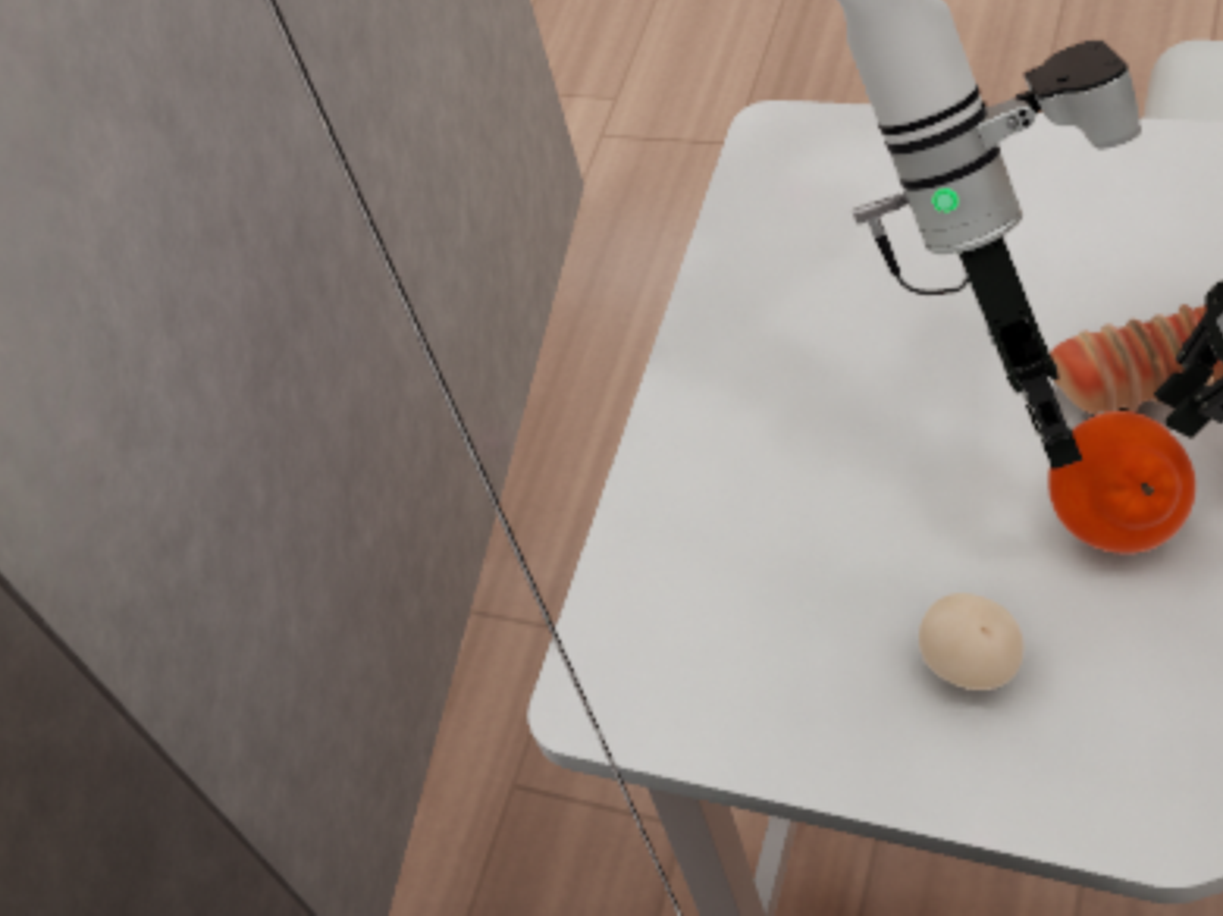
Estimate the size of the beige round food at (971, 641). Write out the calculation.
Real size: about 6.0 cm
Endpoints: (925, 618), (1019, 665)
Size in the image = sqrt((1019 - 925)^2 + (665 - 618)^2) = 105 px
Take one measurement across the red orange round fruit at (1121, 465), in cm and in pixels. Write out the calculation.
Real size: about 8.6 cm
Endpoints: (1121, 411), (1121, 551)
Size in the image = 551 - 411 = 140 px
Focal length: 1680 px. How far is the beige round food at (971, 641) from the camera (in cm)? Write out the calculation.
Depth = focal length * real size / size in the image = 1680 * 6.0 / 105 = 96.0 cm
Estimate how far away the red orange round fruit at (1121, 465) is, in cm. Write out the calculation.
Depth = focal length * real size / size in the image = 1680 * 8.6 / 140 = 103.2 cm
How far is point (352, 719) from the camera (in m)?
1.724
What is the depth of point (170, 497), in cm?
135.8
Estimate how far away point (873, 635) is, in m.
1.072
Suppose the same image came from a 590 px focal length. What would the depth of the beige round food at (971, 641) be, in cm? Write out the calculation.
Depth = focal length * real size / size in the image = 590 * 6.0 / 105 = 33.7 cm
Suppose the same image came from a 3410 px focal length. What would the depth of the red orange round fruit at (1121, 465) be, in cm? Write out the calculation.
Depth = focal length * real size / size in the image = 3410 * 8.6 / 140 = 209.5 cm
